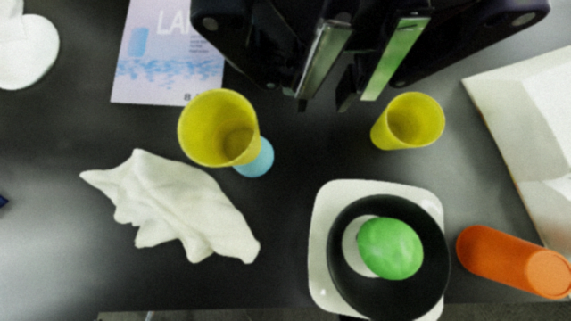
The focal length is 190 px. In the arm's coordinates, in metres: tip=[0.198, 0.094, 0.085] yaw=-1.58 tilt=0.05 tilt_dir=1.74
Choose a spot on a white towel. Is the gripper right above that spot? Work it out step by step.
White towel: pixel (208, 218)
Spot straight below the gripper: (307, 145)
Gap right in the image ≈ -0.147 m
Gap up in the image ≈ -0.119 m
Image right, in the arm's axes = (cos(yaw), sin(yaw)) = (cos(-1.58), sin(-1.58)) = (-0.009, -1.000)
Image up, in the arm's axes = (-sin(yaw), cos(yaw)) = (1.000, -0.009)
Move = gap right × image right + gap up × image up = -0.147 × (-0.009, -1.000) + (-0.119) × (1.000, -0.009) = (-0.118, 0.148) m
New position = tip + move = (0.198, 0.094) + (-0.118, 0.148) = (0.080, 0.242) m
Length of the move = √((-0.118)² + 0.148²) = 0.189 m
Lined up (within 0.02 m)? 0.189 ≥ 0.02, so no
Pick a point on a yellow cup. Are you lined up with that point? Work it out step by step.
Yellow cup: pixel (212, 126)
Spot straight below the gripper: (307, 145)
Gap right in the image ≈ -0.122 m
Gap up in the image ≈ -0.001 m
Image right, in the arm's axes = (cos(yaw), sin(yaw)) = (cos(-1.58), sin(-1.58)) = (-0.009, -1.000)
Image up, in the arm's axes = (-sin(yaw), cos(yaw)) = (1.000, -0.009)
Move = gap right × image right + gap up × image up = -0.122 × (-0.009, -1.000) + (-0.001) × (1.000, -0.009) = (0.000, 0.122) m
New position = tip + move = (0.198, 0.094) + (0.000, 0.122) = (0.198, 0.216) m
Length of the move = √(0.000² + 0.122²) = 0.122 m
Lined up (within 0.02 m)? 0.122 ≥ 0.02, so no
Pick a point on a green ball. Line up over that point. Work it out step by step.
Green ball: pixel (402, 252)
Spot straight below the gripper: (307, 145)
Gap right in the image ≈ 0.106 m
Gap up in the image ≈ -0.155 m
Image right, in the arm's axes = (cos(yaw), sin(yaw)) = (cos(-1.58), sin(-1.58)) = (-0.009, -1.000)
Image up, in the arm's axes = (-sin(yaw), cos(yaw)) = (1.000, -0.009)
Move = gap right × image right + gap up × image up = 0.106 × (-0.009, -1.000) + (-0.155) × (1.000, -0.009) = (-0.156, -0.105) m
New position = tip + move = (0.198, 0.094) + (-0.156, -0.105) = (0.042, -0.011) m
Length of the move = √((-0.156)² + (-0.105)²) = 0.188 m
Already lined up (within 0.02 m)? 0.188 ≥ 0.02, so no
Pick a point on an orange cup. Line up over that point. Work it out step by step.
Orange cup: pixel (482, 251)
Spot straight below the gripper: (307, 145)
Gap right in the image ≈ 0.242 m
Gap up in the image ≈ -0.169 m
Image right, in the arm's axes = (cos(yaw), sin(yaw)) = (cos(-1.58), sin(-1.58)) = (-0.009, -1.000)
Image up, in the arm's axes = (-sin(yaw), cos(yaw)) = (1.000, -0.009)
Move = gap right × image right + gap up × image up = 0.242 × (-0.009, -1.000) + (-0.169) × (1.000, -0.009) = (-0.171, -0.240) m
New position = tip + move = (0.198, 0.094) + (-0.171, -0.240) = (0.027, -0.146) m
Length of the move = √((-0.171)² + (-0.240)²) = 0.295 m
Already lined up (within 0.02 m)? 0.295 ≥ 0.02, so no
